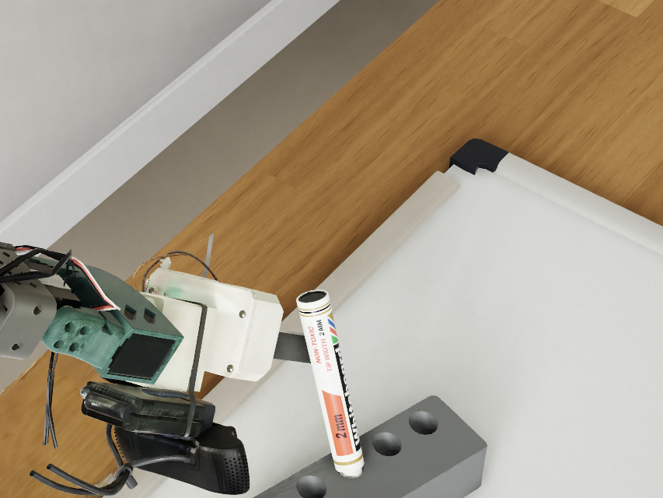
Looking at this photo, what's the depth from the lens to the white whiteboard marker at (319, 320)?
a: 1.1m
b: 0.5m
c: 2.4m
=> a
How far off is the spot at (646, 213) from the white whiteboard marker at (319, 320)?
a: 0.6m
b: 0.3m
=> b
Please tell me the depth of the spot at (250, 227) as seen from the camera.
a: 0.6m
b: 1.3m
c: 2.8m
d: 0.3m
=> b
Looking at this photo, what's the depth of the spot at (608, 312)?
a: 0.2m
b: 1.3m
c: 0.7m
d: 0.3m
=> b
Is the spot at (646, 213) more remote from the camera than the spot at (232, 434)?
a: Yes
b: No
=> a
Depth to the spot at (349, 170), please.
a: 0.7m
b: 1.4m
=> b
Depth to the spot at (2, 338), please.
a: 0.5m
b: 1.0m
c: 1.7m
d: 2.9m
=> b
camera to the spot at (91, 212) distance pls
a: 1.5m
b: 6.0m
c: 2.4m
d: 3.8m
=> c
